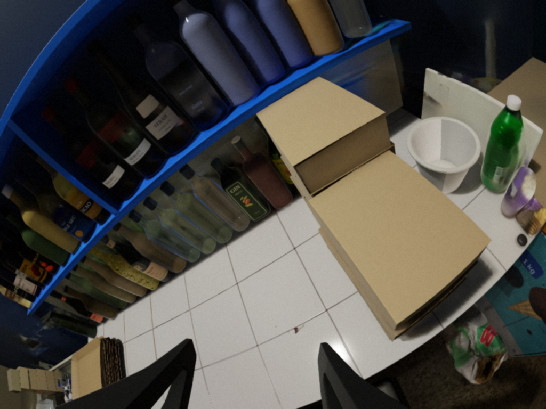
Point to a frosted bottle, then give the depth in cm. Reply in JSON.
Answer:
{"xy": [213, 57], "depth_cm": 39.4}

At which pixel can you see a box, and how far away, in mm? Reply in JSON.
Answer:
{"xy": [303, 123], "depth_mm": 382}

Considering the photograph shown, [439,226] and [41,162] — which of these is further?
[41,162]

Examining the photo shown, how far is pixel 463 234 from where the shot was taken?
9.32 inches

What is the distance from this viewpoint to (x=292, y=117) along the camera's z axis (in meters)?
0.41

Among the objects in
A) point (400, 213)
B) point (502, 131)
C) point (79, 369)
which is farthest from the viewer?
point (79, 369)

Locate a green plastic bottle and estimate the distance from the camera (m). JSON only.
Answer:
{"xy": [499, 136], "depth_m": 0.336}

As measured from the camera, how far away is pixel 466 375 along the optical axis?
0.58 m

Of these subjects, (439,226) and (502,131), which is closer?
(439,226)

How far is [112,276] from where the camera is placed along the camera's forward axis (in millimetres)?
731

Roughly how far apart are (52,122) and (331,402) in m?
0.62

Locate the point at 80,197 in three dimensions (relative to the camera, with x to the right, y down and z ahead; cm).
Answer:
(-46.8, -1.8, 46.5)

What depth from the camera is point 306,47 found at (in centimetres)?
44.7

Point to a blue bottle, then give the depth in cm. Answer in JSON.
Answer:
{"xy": [244, 35], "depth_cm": 39.3}

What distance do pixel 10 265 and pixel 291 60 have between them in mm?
1087

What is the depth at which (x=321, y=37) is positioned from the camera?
0.42m

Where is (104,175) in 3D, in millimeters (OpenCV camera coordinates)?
(-378, -65, 456)

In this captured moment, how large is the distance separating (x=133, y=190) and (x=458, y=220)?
0.63 meters

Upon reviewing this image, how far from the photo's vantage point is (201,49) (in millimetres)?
380

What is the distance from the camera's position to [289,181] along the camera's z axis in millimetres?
728

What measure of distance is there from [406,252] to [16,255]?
3.441ft
